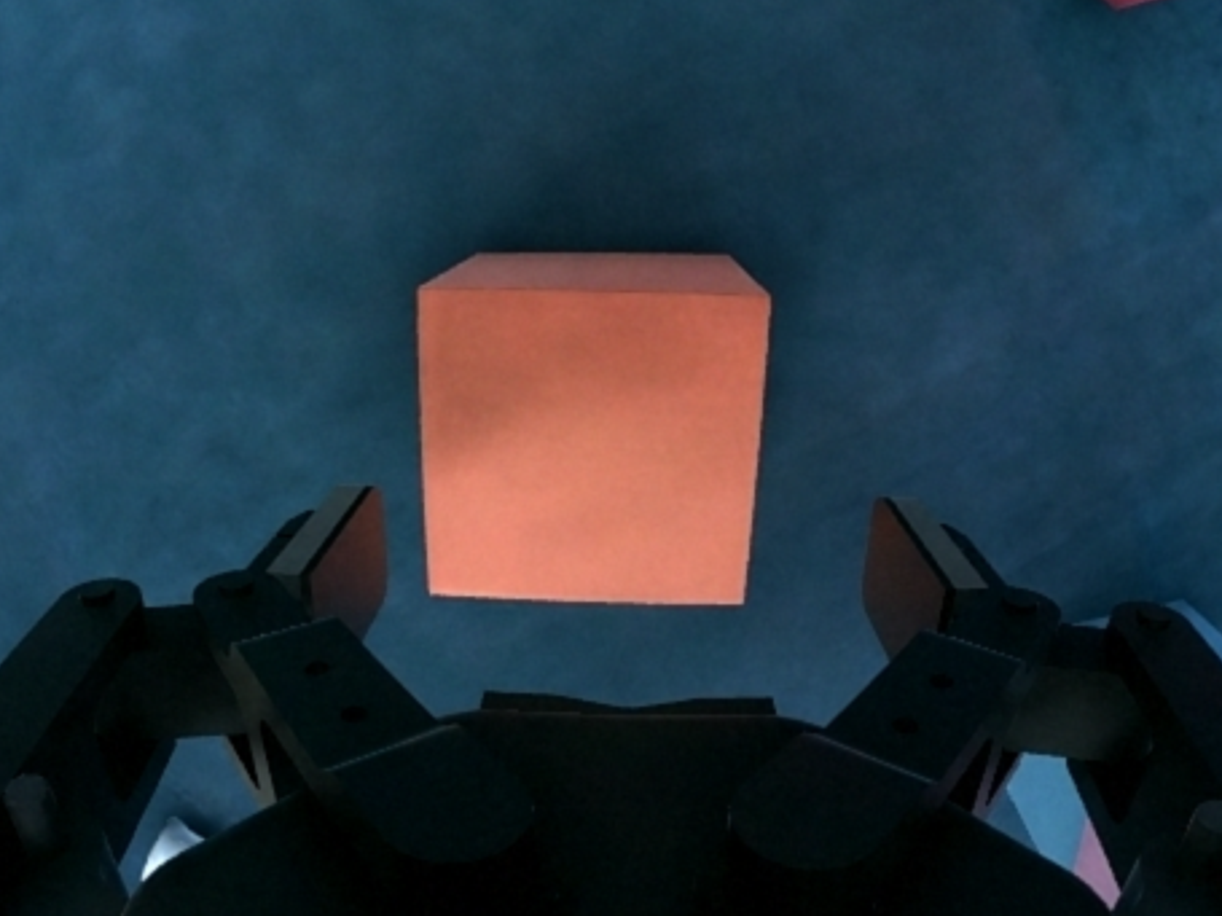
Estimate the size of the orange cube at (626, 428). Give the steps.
True span ≈ 7.1 cm
Edges: (421, 428), (759, 428)
Apparent span = 759 - 421 = 338 px
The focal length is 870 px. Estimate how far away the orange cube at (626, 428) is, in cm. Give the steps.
Distance = focal length · true span / apparent span = 870 · 7.1 / 338 = 18.3 cm
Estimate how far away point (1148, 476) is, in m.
0.253
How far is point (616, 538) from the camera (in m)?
0.187
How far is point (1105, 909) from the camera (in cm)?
5.4
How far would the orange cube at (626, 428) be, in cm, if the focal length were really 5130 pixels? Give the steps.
Distance = focal length · true span / apparent span = 5130 · 7.1 / 338 = 107.8 cm
